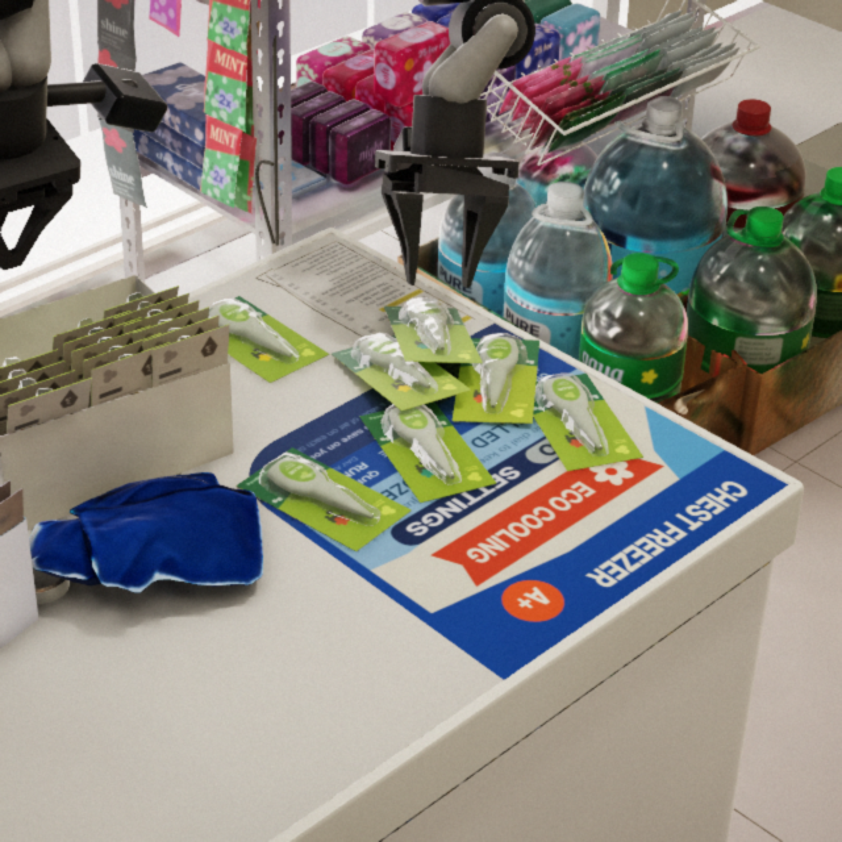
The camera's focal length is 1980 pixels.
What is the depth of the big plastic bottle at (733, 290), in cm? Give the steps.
Real size: about 18.0 cm
Edges: (689, 290), (817, 290)
Size in the image = 817 - 689 = 128 px
Depth = focal length * real size / size in the image = 1980 * 18.0 / 128 = 278.4 cm
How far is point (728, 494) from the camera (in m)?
1.43
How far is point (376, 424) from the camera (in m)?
1.49
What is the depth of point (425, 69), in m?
2.92
